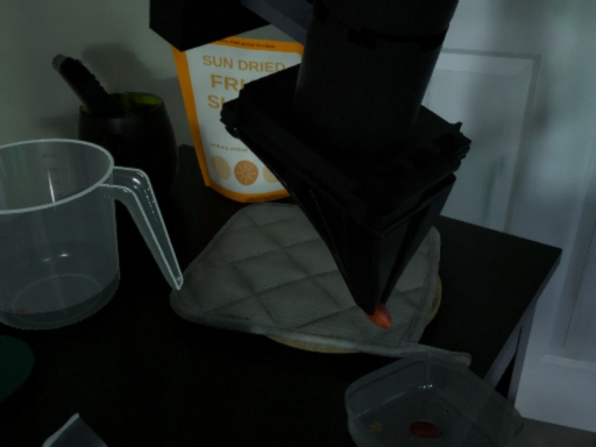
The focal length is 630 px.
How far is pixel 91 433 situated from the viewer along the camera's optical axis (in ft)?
1.03

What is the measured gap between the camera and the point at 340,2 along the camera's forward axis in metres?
0.24

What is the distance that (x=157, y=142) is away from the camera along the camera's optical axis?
65.5 centimetres

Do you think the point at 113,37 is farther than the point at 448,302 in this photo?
Yes

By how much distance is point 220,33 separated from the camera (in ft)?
1.01

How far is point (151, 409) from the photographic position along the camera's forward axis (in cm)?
43.3

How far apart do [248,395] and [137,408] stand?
0.248ft

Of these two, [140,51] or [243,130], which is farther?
[140,51]

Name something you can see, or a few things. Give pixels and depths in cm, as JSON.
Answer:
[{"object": "dark elongated handle", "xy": [90, 98], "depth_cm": 62.6}, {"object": "translucent jug", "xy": [42, 212], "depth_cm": 43.8}]

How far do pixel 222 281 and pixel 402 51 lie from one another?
329 mm

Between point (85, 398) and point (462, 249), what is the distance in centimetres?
36.8

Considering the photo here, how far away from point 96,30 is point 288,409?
49.7 cm

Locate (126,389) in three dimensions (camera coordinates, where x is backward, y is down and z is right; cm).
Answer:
(-45.0, 11.7, -12.2)

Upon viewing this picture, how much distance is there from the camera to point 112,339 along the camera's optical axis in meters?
0.50

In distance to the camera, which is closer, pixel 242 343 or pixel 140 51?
pixel 242 343

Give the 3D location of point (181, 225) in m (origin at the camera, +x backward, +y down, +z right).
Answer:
(-0.663, 0.002, -0.122)

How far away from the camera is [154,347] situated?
0.49 meters

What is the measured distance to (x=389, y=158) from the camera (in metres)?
0.28
